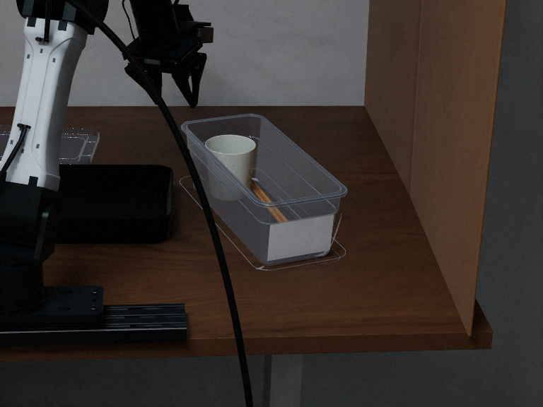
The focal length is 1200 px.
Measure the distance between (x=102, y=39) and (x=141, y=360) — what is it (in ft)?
2.19

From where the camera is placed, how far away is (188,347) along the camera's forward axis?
1.45m

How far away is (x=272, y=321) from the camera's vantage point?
4.886 feet

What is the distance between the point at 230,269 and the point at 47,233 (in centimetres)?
31.2

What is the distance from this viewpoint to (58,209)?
4.579 feet

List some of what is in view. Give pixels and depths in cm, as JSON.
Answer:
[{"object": "black cable", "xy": [244, 380], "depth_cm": 133.2}]

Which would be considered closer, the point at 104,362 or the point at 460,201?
the point at 460,201

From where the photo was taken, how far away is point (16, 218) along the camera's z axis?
1.36 meters

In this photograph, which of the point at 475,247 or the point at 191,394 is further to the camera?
the point at 191,394

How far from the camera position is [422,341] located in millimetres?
1483

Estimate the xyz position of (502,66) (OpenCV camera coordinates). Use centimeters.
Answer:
(42.3, -25.1, 219.9)

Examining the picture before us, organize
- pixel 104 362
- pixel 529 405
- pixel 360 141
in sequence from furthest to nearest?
pixel 529 405 > pixel 104 362 > pixel 360 141

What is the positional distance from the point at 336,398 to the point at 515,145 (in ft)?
2.11

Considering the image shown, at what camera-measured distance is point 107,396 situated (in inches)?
94.94

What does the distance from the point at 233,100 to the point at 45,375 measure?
0.68 metres

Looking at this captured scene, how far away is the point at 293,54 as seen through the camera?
84.26 inches

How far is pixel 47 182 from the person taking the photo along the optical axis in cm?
138.0

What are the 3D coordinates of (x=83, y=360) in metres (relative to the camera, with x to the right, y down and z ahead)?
(-0.372, 0.311, 2.369)
